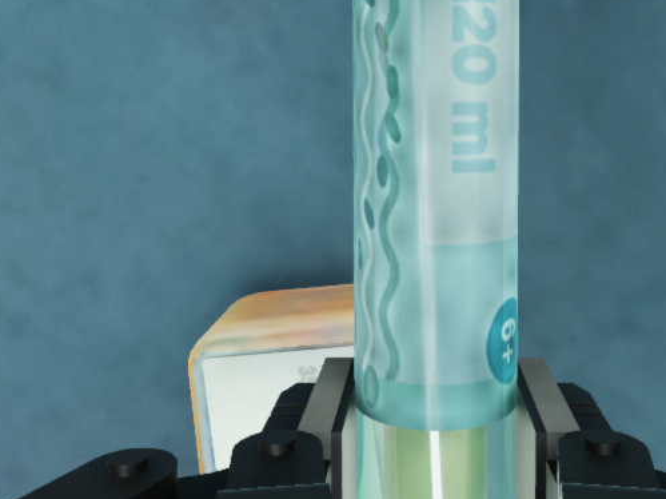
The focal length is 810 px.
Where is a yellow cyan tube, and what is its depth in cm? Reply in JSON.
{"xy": [441, 422], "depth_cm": 12.7}
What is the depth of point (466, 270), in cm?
12.6
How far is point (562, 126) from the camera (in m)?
0.257
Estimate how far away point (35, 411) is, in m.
0.265
